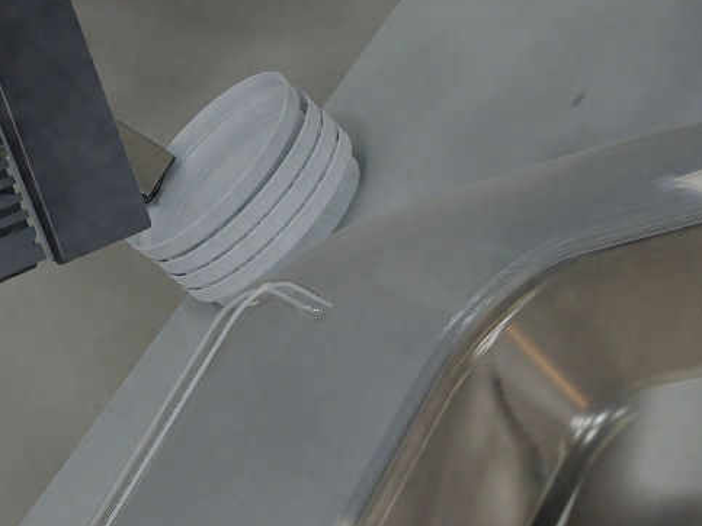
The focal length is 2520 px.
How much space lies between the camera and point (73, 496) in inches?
40.16

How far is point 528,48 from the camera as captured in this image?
3.250 ft

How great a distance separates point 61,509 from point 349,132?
0.20m

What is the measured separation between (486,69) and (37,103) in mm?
513

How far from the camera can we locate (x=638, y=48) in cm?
91.5

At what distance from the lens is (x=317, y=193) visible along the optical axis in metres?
1.00

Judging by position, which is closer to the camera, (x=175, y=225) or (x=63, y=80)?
(x=63, y=80)

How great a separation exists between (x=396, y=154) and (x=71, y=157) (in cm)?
50.8

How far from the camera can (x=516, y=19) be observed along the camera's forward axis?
102.0cm

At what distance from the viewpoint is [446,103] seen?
1.01m

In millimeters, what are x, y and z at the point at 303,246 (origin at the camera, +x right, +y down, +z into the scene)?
(-19, -7, 1001)

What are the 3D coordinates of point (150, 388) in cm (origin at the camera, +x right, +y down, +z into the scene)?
(-8.3, 5.2, 103.8)

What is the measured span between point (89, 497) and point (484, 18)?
256 mm

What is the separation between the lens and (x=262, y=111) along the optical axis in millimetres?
1056

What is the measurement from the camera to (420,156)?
996 mm

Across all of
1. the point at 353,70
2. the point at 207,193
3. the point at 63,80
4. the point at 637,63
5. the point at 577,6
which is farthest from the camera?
the point at 353,70

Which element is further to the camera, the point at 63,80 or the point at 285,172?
the point at 285,172

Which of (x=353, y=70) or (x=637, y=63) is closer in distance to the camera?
(x=637, y=63)

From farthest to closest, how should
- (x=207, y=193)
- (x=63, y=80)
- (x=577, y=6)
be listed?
(x=207, y=193)
(x=577, y=6)
(x=63, y=80)

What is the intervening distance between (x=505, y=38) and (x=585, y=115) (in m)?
0.11

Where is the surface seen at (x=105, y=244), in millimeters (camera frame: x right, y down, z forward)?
(-50, -4, 517)

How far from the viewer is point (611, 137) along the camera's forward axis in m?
0.88
